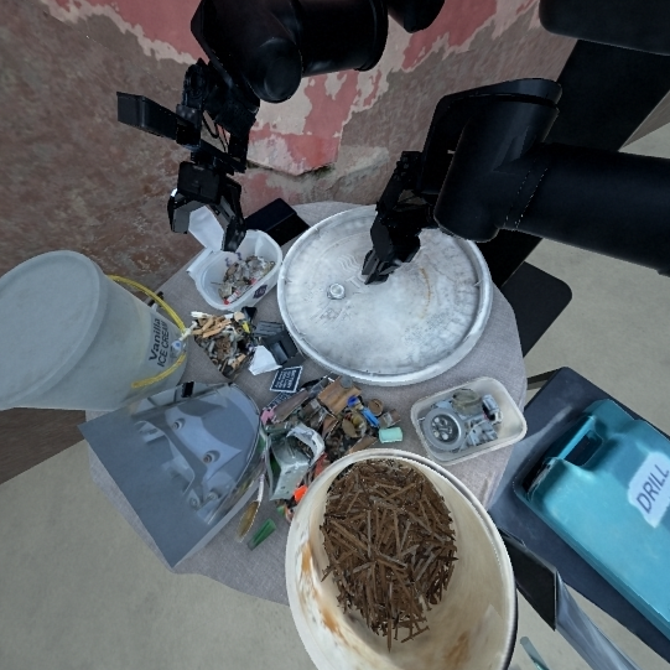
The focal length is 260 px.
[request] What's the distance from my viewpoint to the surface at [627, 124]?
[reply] About 46.9 centimeters.
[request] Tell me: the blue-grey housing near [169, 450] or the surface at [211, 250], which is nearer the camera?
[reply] The blue-grey housing near [169, 450].
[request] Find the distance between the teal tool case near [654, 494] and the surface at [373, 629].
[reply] About 60.7 centimeters.
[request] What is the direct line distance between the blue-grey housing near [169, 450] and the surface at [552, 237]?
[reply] About 58.8 centimeters.
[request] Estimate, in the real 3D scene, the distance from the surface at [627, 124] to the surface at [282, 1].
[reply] About 55.7 centimeters.
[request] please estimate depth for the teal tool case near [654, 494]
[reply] About 52.9 centimeters.
